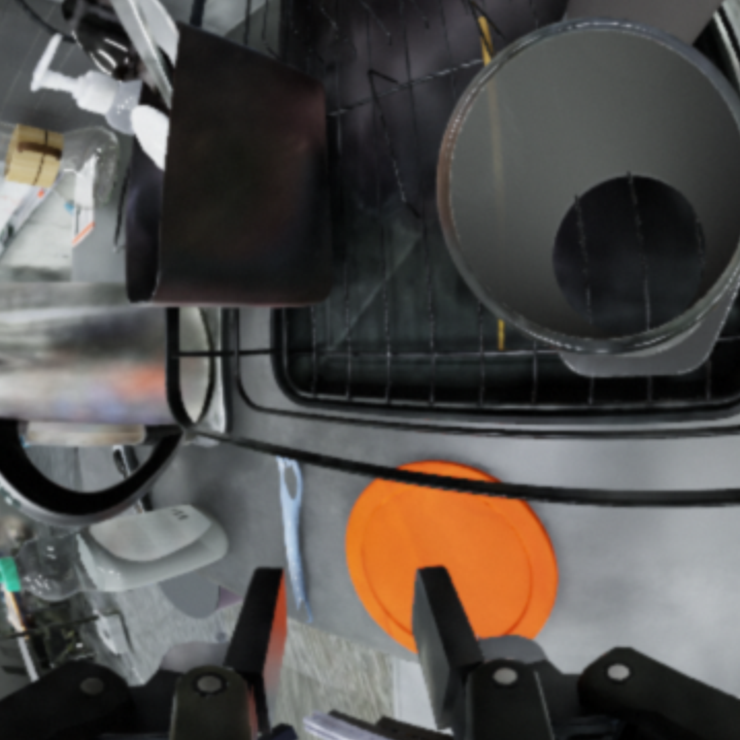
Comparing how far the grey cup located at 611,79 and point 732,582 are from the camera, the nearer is the grey cup located at 611,79.
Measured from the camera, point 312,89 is 9.6 inches away.
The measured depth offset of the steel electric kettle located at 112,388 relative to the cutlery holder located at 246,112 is 4.5 inches.
